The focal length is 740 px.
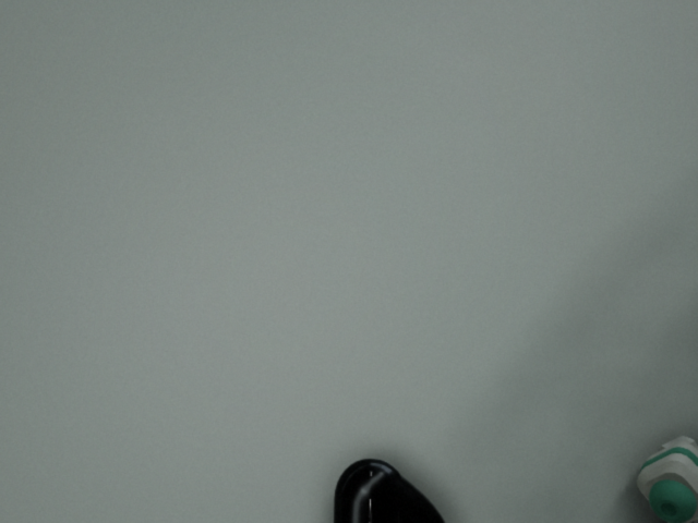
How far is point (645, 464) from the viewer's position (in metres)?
0.16

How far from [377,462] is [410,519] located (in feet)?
0.05

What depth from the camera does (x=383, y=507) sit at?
0.16 m

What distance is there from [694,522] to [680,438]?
0.02 metres

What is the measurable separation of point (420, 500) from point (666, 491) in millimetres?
51

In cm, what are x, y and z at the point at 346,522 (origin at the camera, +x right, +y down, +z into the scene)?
(-0.1, 5.8, 16.3)

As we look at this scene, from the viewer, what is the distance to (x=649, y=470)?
157 millimetres

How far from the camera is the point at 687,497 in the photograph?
0.15 meters

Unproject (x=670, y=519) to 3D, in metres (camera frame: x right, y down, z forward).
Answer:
(0.065, 0.053, 0.151)

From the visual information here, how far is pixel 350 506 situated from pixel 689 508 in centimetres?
7.0

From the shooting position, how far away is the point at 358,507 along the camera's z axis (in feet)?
0.54

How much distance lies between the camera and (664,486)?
151 millimetres

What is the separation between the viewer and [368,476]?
16.4 centimetres

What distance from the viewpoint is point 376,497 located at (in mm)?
163

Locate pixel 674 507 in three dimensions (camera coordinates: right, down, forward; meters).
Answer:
(0.066, 0.050, 0.151)

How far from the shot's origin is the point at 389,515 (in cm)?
16.3
